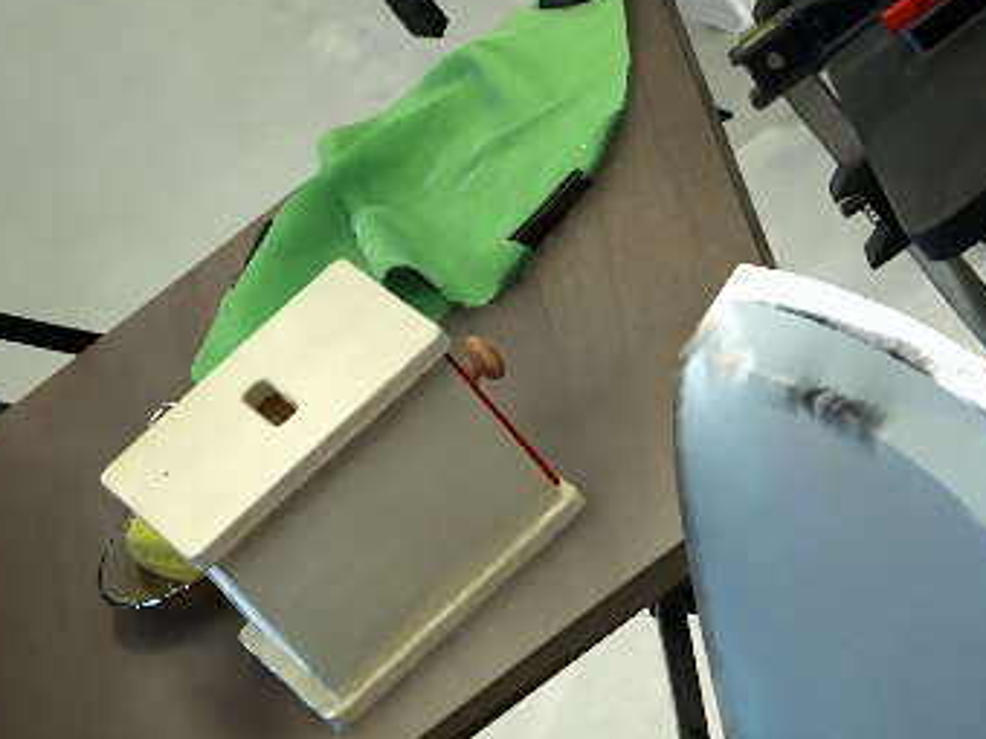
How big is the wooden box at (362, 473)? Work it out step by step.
Actual size ≈ 14.2 cm
Edges: (229, 596), (463, 381)
Size in the image = √((463 − 229)² + (596 − 381)²) = 318 px
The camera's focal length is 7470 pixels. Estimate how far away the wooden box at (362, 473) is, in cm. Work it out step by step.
Depth = focal length × actual size / size in the image = 7470 × 14.2 / 318 = 333.6 cm
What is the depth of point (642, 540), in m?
3.234
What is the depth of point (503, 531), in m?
3.288
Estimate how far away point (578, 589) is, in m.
3.239
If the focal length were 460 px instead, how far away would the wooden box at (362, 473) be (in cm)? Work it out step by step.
Depth = focal length × actual size / size in the image = 460 × 14.2 / 318 = 20.5 cm
